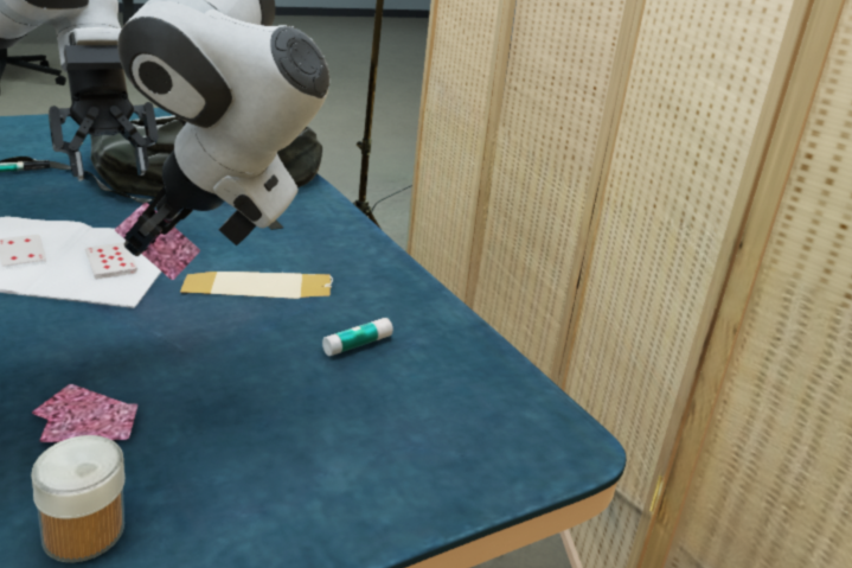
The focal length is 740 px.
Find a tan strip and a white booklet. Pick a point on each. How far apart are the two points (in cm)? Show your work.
Tan strip: at (243, 280), depth ≈ 110.5 cm
White booklet: at (70, 273), depth ≈ 106.5 cm
Gap across the image ≈ 23.9 cm
Depth gap = 110.5 - 106.5 = 4.0 cm
Total distance = √(gap across the image² + depth gap²) = √(23.9² + 4.0²) = 24.2 cm
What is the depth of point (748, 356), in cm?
106.8
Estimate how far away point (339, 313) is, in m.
1.060
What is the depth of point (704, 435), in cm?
113.5
